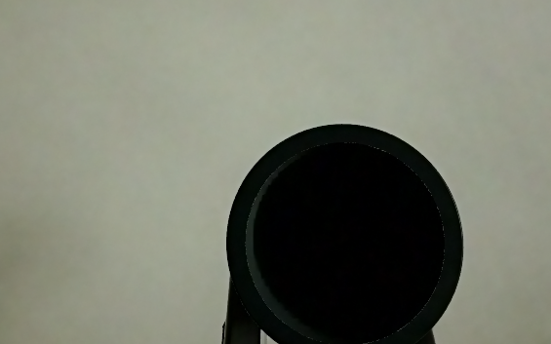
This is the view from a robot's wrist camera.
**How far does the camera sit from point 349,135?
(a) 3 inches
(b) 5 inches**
(a) 3 inches

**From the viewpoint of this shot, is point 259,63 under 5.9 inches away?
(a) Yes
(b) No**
(b) No

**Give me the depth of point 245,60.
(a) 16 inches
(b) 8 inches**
(b) 8 inches

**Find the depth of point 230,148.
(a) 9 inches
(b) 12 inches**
(a) 9 inches

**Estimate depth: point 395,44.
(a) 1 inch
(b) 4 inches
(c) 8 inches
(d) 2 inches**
(c) 8 inches

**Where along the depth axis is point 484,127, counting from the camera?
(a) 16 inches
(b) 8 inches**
(b) 8 inches

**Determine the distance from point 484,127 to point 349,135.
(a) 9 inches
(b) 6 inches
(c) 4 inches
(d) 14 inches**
(b) 6 inches

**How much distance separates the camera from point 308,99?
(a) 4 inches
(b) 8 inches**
(b) 8 inches

